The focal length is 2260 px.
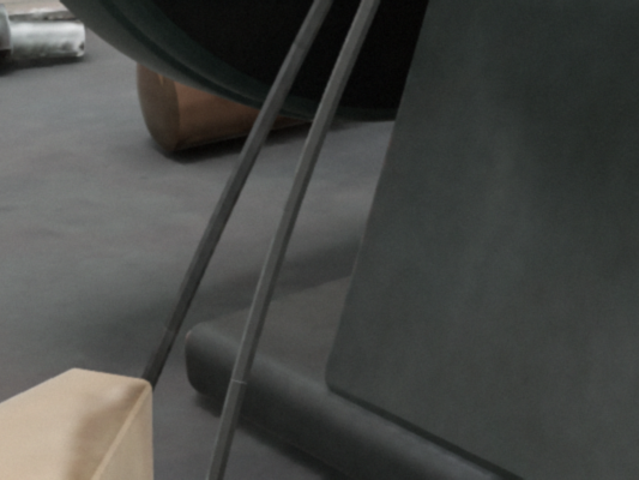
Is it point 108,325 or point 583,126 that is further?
point 108,325

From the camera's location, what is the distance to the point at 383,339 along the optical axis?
30.0 cm

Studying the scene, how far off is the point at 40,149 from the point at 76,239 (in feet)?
0.199

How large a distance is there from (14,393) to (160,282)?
4.9cm

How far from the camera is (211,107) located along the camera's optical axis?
453 mm

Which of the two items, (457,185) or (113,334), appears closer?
(457,185)

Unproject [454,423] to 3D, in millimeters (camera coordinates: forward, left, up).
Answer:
(286, -17, -23)

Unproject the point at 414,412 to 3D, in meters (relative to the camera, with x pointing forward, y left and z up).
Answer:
(0.293, -0.012, -0.022)

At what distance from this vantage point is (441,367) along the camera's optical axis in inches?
11.41

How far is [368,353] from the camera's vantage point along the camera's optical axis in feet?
0.992

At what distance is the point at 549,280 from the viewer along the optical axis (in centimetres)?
27.6

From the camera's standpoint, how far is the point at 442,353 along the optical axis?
0.951 ft

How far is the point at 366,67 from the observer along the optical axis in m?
0.363

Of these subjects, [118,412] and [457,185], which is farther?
[457,185]

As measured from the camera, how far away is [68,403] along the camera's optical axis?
228mm

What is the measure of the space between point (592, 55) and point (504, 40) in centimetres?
1.7

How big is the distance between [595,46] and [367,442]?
0.205 ft
